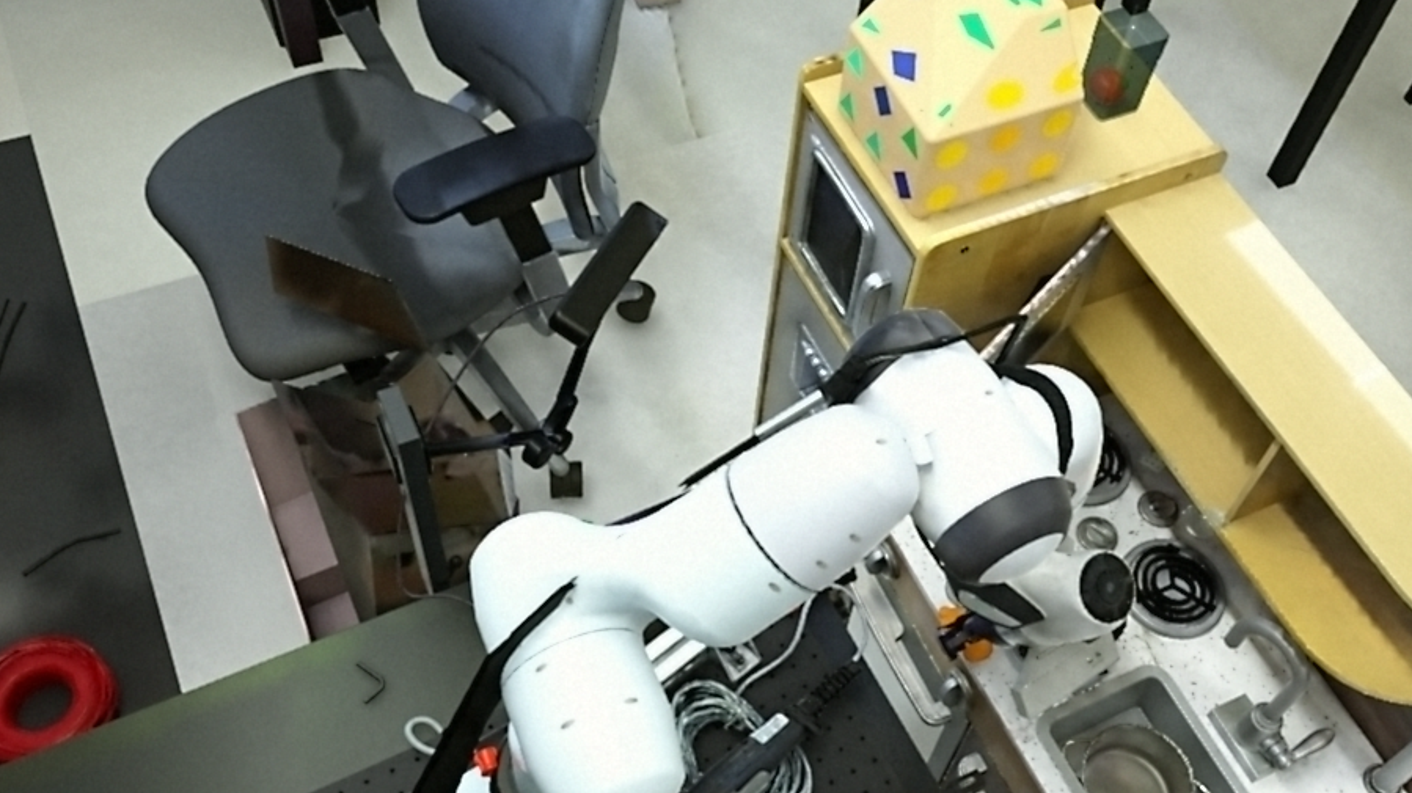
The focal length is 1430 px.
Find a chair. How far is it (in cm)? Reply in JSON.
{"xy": [520, 7], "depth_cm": 200.9}
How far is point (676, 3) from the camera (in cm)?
311.8
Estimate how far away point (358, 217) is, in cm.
209.7
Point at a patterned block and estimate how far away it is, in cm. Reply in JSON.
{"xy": [988, 104], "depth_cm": 138.4}
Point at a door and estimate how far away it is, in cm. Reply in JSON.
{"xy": [841, 236], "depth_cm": 160.8}
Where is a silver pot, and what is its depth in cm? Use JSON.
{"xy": [1125, 784], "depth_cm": 168.3}
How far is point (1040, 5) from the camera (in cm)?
139.5
